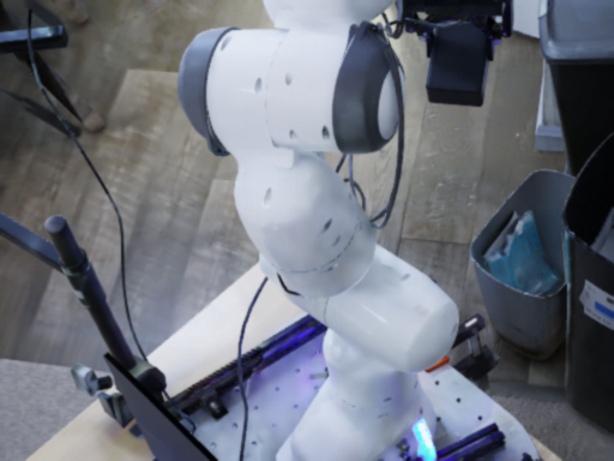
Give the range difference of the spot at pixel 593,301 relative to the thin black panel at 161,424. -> The spot at pixel 593,301 is 2.1 ft farther back.
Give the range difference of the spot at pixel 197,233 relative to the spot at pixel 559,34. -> The spot at pixel 197,233 is 2.0 ft farther back.
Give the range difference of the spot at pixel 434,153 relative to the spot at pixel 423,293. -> The spot at pixel 434,153 is 5.2 ft farther back.
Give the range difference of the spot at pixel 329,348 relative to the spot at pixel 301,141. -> The spot at pixel 329,348 is 1.2 ft farther back.
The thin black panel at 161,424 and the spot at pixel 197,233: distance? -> That's roughly 4.6 ft.
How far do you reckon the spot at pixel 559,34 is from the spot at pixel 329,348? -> It comes to 3.3 ft.
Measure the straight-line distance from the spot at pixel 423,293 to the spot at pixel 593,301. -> About 2.9 ft apart.
